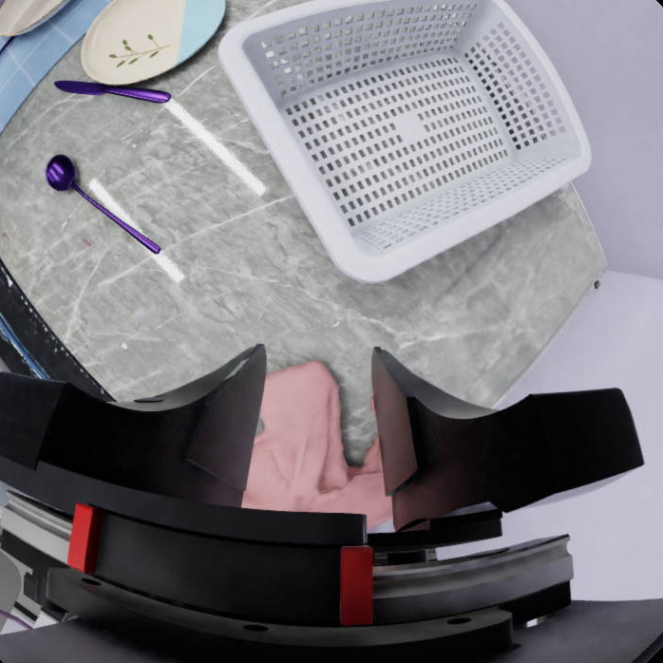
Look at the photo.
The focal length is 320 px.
Prompt: Determine whether the point at (31,412) or the point at (284,26) is closer to the camera.
Response: point at (31,412)

Prompt: Determine whether the purple spoon located at (61,165) or the plastic basket located at (241,56) is closer to the camera.
Response: plastic basket

Prompt: Determine whether the point at (148,117) or the point at (291,156) is closer to the camera.
Response: point at (291,156)

